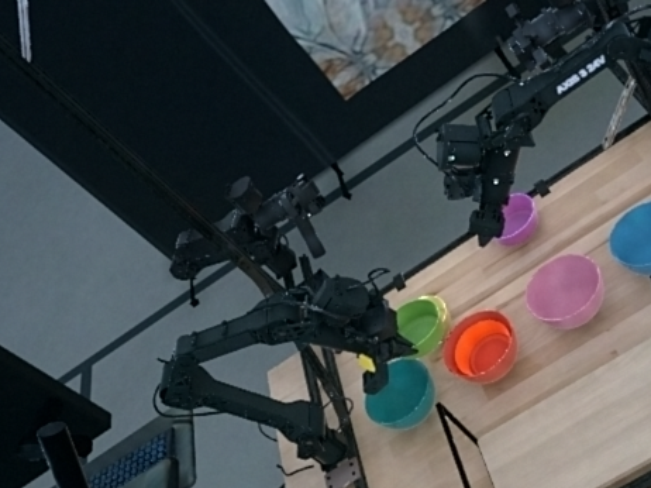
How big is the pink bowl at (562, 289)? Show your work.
Real size ≈ 15.1 cm
Edge pixels: (525, 291), (604, 291)
Size in pixels = 604 - 525 = 79 px
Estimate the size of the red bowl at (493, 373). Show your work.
Real size ≈ 14.5 cm
Edge pixels: (455, 375), (510, 320)
Size in pixels = √((510 - 455)² + (375 - 320)²) = 78 px
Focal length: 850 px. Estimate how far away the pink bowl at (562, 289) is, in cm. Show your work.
Distance = focal length × real size / size in pixels = 850 × 15.1 / 79 = 162.5 cm
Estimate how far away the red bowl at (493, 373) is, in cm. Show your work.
Distance = focal length × real size / size in pixels = 850 × 14.5 / 78 = 158.0 cm
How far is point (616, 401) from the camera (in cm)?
139.4
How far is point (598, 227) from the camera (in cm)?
168.3
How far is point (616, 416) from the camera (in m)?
1.379
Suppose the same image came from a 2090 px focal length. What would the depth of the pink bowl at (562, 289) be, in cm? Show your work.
Distance = focal length × real size / size in pixels = 2090 × 15.1 / 79 = 399.5 cm
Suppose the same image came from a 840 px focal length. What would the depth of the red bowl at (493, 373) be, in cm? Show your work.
Distance = focal length × real size / size in pixels = 840 × 14.5 / 78 = 156.2 cm
